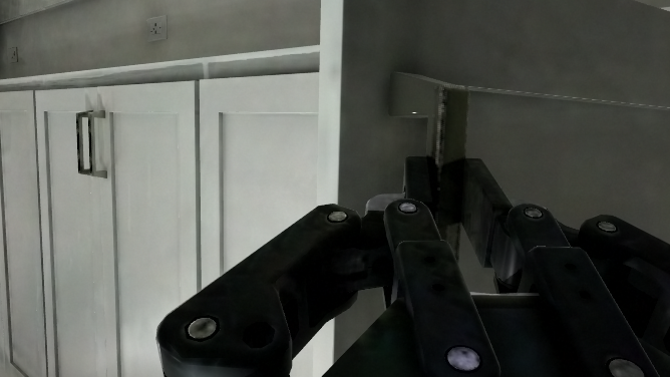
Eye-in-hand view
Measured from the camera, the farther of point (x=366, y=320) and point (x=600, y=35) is point (x=600, y=35).
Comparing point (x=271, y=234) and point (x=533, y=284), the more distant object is point (x=271, y=234).
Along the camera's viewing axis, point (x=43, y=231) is 138.4 cm out.
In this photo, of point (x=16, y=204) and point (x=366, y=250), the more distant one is point (x=16, y=204).
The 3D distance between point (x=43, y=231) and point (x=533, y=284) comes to 154.4 cm.
